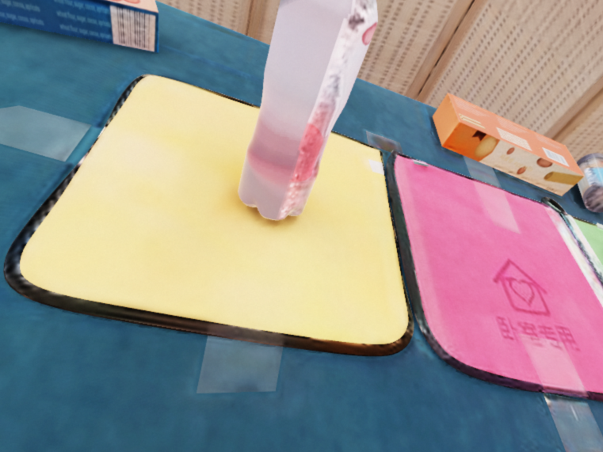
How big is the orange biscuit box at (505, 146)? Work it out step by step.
Actual size ≈ 25.2 cm
Endpoints: (433, 114), (580, 180)
Size in the image = √((580 - 433)² + (180 - 114)²) = 161 px
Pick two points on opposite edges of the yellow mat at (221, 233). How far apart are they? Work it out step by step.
Actual size ≈ 31.1 cm
Endpoints: (83, 156), (410, 339)
Size in the image = √((410 - 83)² + (339 - 156)²) = 375 px
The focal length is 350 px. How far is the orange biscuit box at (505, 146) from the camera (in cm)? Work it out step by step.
Depth = focal length × actual size / size in the image = 350 × 25.2 / 161 = 54.8 cm
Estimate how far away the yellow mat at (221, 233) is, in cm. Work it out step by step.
Depth = focal length × actual size / size in the image = 350 × 31.1 / 375 = 29.0 cm
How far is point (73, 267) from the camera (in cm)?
23.4
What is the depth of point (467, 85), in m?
0.96
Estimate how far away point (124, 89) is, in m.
0.36
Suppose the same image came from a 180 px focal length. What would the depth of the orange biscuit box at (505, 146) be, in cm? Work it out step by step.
Depth = focal length × actual size / size in the image = 180 × 25.2 / 161 = 28.2 cm
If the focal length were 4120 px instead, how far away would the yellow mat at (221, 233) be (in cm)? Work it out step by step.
Depth = focal length × actual size / size in the image = 4120 × 31.1 / 375 = 341.7 cm
